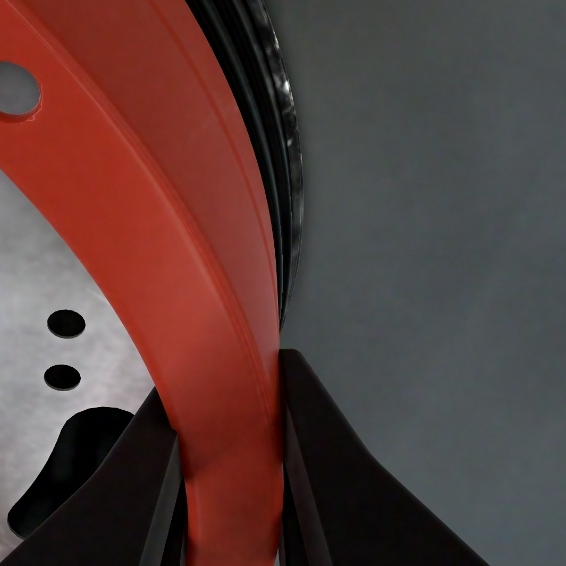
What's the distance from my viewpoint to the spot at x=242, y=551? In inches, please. 4.2 in from the camera.
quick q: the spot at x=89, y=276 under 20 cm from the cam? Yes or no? yes
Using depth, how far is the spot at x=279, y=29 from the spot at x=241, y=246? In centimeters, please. Roughly 6.5 cm.
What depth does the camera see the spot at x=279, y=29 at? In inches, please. It's about 5.5 in away.
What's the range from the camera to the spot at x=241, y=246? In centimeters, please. That's 9.1 cm.
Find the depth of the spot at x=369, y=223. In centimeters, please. 16.8 cm or so.
